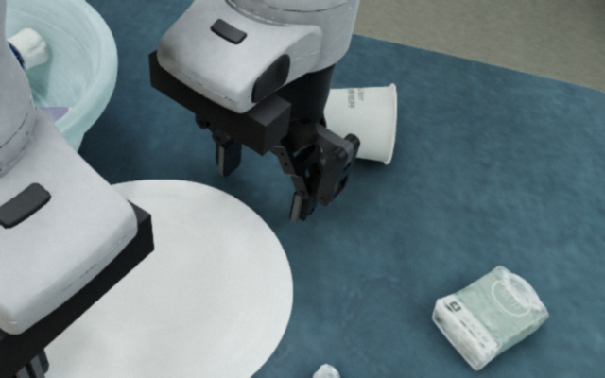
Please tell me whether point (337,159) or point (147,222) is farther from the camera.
point (337,159)
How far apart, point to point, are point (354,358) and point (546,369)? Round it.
15 cm
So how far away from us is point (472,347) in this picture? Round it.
47 cm
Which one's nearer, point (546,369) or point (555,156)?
point (546,369)
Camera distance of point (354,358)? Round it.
47 cm
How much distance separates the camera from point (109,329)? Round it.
43 cm
